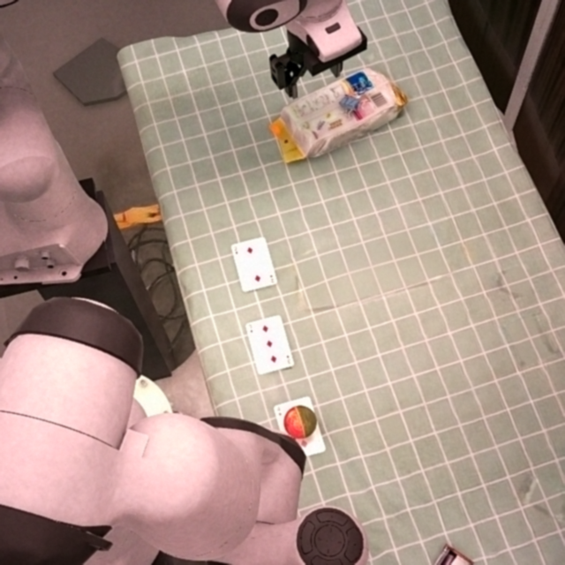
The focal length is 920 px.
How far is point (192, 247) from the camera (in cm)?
151.3
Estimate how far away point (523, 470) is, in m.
1.339
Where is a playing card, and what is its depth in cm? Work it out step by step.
Position in the image: (266, 351)
Edge pixels: (263, 319), (276, 369)
Apparent span = √((276 - 263)² + (369 - 319)²) = 52 px
True span ≈ 8.5 cm
Distance from the camera = focal length × true span / apparent span = 920 × 8.5 / 52 = 150.4 cm
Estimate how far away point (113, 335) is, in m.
0.706
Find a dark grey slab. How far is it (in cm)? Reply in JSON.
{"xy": [91, 72], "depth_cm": 257.7}
